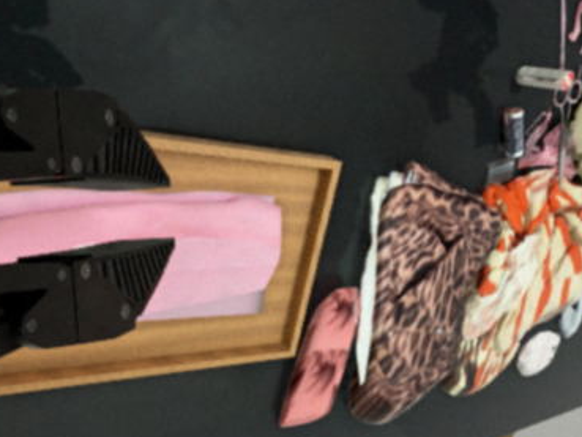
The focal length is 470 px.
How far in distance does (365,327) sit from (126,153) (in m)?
0.425

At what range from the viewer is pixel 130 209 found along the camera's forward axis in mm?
371

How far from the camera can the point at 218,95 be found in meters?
0.399

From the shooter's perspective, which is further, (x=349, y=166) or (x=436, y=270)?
(x=436, y=270)

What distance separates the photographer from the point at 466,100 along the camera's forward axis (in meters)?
0.528

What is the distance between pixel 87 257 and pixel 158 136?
9.59 inches

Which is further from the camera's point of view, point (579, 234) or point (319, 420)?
point (579, 234)

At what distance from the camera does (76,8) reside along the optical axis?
1.094 feet

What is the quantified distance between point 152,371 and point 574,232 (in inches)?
24.21

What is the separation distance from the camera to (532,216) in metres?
0.613

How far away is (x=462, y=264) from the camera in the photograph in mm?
561

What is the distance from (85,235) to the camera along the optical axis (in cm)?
35.7

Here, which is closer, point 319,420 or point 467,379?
point 319,420

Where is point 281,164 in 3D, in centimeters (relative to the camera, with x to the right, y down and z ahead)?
(-0.7, -4.9, 44.0)

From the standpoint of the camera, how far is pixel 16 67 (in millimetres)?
329

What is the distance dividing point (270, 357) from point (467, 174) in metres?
0.324

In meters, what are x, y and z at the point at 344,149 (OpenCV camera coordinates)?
(0.056, -0.069, 0.476)
